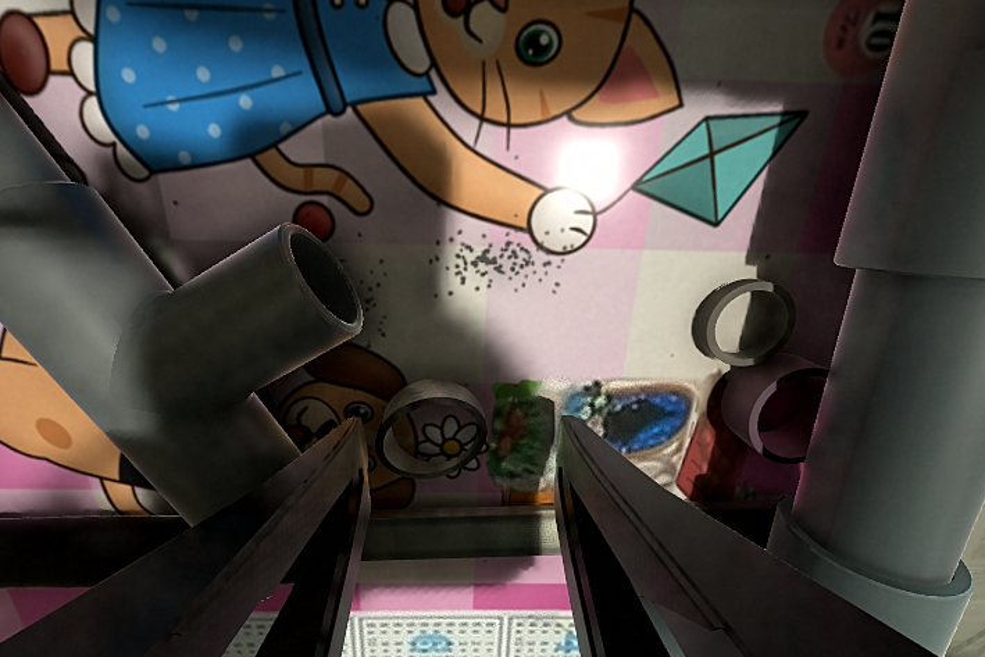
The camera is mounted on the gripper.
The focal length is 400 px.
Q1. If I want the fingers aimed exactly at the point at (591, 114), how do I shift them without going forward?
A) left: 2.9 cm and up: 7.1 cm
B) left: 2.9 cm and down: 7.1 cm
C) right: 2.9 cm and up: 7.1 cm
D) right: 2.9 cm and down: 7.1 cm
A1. C

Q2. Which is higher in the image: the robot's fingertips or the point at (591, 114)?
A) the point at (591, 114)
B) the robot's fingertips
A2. A

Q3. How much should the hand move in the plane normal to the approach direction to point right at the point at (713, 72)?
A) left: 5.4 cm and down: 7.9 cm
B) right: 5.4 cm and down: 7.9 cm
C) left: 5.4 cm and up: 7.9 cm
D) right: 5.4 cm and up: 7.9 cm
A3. D

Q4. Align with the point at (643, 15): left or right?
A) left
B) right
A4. B

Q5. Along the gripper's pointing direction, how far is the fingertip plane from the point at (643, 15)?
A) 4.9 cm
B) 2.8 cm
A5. B

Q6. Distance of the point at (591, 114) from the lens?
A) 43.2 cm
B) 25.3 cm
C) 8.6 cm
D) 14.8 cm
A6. C

